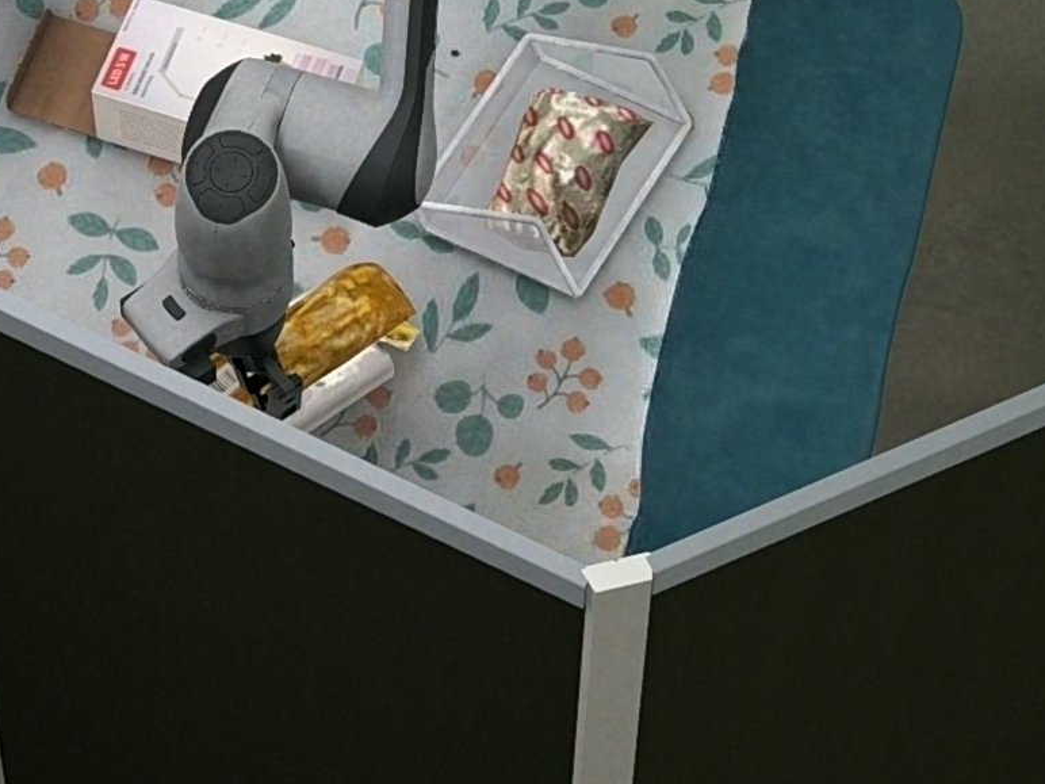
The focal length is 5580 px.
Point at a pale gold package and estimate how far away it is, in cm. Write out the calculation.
Location: (570, 195)
Endpoints: (515, 139), (610, 191)
Apparent span = sqrt((610 - 515)**2 + (191 - 139)**2) = 108 px
Actual span ~ 9.1 cm
Depth = focal length * actual span / apparent span = 5580 * 9.1 / 108 = 470.2 cm
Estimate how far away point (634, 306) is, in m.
4.565
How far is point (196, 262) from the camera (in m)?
4.164
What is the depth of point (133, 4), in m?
4.584
